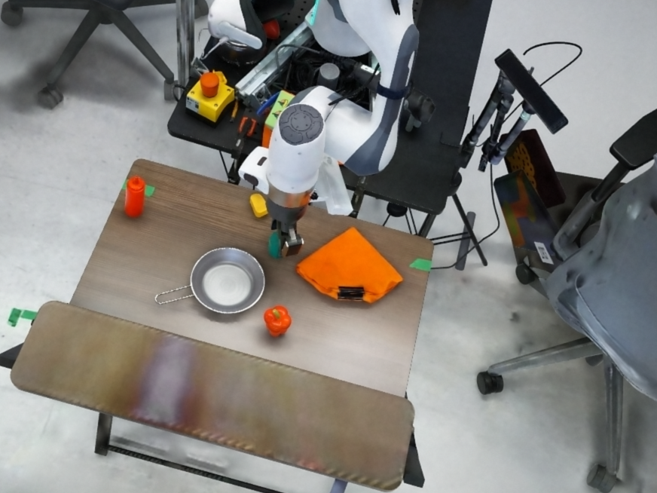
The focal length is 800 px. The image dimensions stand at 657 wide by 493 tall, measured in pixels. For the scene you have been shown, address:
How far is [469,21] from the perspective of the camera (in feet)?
6.34

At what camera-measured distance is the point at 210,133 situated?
5.434ft

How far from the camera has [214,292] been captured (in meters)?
1.48

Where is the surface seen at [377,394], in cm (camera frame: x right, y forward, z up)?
(8.0, 129.3, -24.0)

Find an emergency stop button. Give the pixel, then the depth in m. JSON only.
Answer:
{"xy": [212, 98], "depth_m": 1.629}

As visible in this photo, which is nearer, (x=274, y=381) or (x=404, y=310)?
(x=274, y=381)

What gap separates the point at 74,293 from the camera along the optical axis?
144.3 centimetres

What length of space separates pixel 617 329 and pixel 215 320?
0.90 metres

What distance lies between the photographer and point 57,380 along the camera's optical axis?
4.039 ft

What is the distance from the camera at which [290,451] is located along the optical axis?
123.1cm

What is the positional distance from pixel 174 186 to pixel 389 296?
480 millimetres

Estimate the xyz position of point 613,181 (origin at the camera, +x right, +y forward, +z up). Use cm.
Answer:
(64.5, 181.1, 14.7)

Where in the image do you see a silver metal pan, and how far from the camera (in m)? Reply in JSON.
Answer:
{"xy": [240, 277], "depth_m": 1.506}

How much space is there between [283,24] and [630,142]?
812mm

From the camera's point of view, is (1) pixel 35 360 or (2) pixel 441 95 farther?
(2) pixel 441 95

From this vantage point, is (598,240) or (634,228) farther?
(598,240)

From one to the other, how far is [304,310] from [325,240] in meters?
0.16

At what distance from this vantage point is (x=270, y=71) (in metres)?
1.70

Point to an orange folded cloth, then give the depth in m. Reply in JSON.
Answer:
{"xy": [359, 264], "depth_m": 1.538}

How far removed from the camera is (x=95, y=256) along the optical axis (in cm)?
148.5
